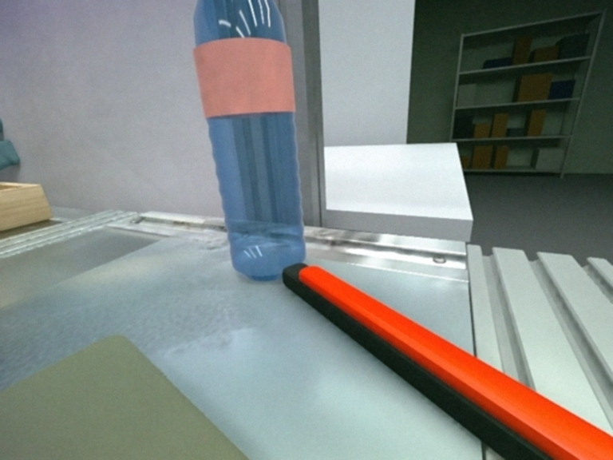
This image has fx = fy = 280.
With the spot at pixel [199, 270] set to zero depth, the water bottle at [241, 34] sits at -8.3 centimeters.
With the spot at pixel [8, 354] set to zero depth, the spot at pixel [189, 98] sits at 19.9 centimeters.
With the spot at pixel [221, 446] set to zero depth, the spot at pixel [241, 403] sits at 3.8 centimeters.
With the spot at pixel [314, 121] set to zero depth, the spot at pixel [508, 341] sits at -15.9 centimeters.
